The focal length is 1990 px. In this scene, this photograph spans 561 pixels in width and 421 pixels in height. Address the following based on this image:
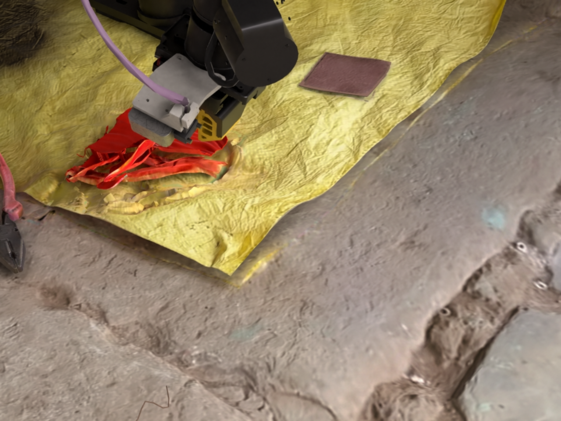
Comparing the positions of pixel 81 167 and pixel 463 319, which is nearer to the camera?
pixel 463 319

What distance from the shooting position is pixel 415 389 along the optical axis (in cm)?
164.8

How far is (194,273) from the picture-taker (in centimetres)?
178.8

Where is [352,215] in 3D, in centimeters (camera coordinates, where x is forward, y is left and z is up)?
(181.0, -6.5, -0.5)

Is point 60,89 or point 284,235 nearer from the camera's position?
point 284,235

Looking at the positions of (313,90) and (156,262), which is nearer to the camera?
(156,262)

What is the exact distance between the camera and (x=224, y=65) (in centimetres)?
175.1

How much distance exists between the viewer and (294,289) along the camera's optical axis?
174.3 cm

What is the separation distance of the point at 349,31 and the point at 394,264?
364 mm

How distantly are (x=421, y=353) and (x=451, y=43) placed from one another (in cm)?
41.8

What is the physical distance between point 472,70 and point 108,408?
0.53 metres

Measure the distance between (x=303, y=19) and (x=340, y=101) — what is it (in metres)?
0.17

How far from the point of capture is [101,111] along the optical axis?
1.98 m

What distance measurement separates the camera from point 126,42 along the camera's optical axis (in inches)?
81.69

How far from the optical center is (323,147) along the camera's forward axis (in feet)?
6.15

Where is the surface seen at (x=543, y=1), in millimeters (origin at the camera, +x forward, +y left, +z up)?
(2031, -269, 213)

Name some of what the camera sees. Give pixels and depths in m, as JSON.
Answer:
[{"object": "red cloth", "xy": [89, 174], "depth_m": 1.890}, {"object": "red handled pliers", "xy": [10, 233], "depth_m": 1.856}]

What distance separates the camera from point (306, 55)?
2003 mm
